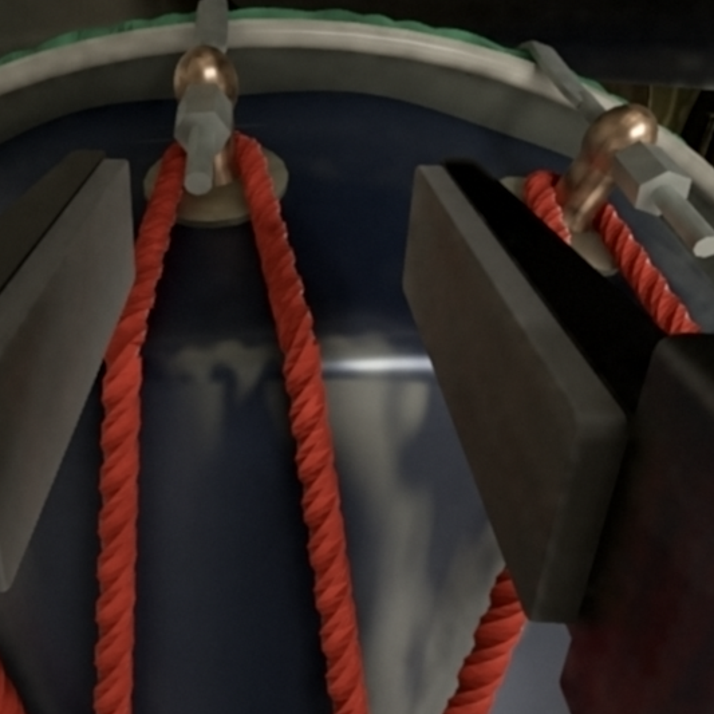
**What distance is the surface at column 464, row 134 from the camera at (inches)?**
About 7.0in

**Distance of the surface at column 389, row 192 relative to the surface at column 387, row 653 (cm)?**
About 8.6cm

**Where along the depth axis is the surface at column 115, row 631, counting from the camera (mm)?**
About 113mm

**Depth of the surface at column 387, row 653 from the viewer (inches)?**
About 5.2in

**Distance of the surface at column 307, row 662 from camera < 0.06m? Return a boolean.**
False

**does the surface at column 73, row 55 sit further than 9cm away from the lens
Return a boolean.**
True

